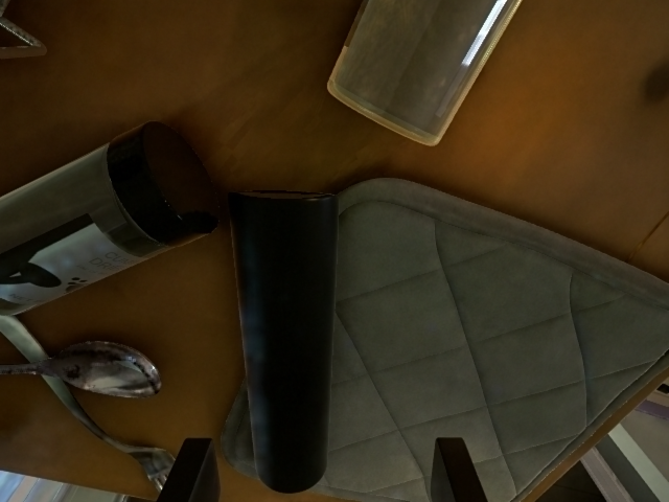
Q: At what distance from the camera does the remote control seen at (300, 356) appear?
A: I'd say 17.2 cm.
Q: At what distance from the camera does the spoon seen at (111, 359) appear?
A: I'd say 20.4 cm.
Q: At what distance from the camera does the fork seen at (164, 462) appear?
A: I'd say 24.3 cm.
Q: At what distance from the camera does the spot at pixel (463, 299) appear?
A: I'd say 18.7 cm.
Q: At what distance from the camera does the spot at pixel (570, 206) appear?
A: I'd say 17.4 cm.
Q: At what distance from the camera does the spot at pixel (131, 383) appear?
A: I'd say 20.3 cm.
